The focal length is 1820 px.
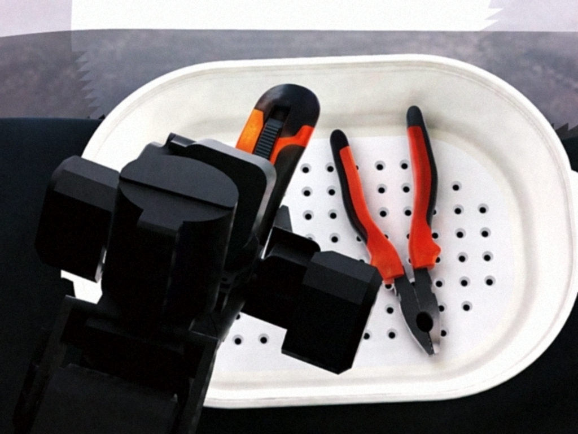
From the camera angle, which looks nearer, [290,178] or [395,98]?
[290,178]

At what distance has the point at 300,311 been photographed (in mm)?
971

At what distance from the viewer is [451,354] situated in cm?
112.7

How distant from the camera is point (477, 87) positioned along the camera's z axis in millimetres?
1144

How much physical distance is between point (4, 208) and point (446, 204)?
28.1 cm

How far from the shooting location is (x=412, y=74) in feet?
3.77

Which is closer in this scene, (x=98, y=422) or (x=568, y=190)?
(x=98, y=422)

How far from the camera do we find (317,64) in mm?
1138

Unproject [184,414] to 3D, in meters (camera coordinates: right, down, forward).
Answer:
(-0.048, 0.090, 0.836)

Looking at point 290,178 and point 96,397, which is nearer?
point 96,397

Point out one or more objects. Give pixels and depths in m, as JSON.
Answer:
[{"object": "orange pliers", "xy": [392, 270], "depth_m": 1.123}]

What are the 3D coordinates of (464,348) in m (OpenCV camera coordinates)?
(0.109, 0.081, 1.128)

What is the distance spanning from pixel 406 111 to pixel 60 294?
0.818ft

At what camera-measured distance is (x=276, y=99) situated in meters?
1.04

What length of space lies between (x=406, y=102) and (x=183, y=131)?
14.4 centimetres

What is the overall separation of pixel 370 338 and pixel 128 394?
1.058 feet

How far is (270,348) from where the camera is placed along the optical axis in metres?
1.13

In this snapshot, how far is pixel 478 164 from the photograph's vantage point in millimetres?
1170
